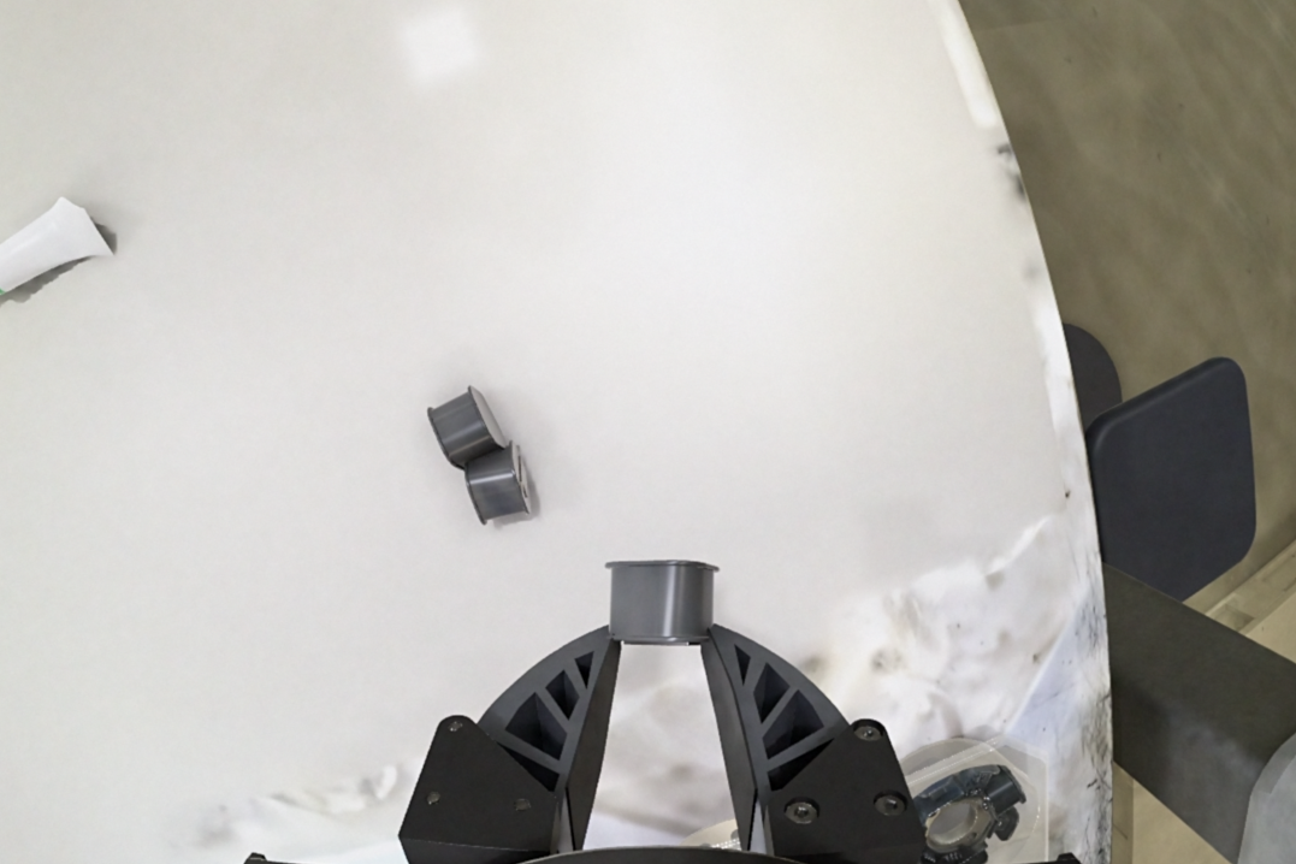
- Planning a pinch grasp on the dark grey spool near (648,608): how wide is it?
- 3cm
